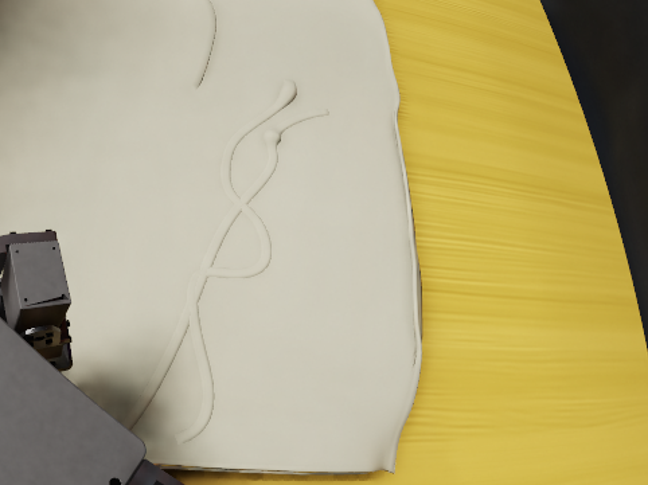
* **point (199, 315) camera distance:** 38.3cm.
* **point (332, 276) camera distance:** 42.4cm.
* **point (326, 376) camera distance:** 38.6cm.
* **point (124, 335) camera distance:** 36.2cm.
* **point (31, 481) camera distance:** 18.1cm.
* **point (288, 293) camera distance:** 40.8cm.
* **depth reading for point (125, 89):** 45.4cm.
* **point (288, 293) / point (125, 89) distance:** 23.1cm.
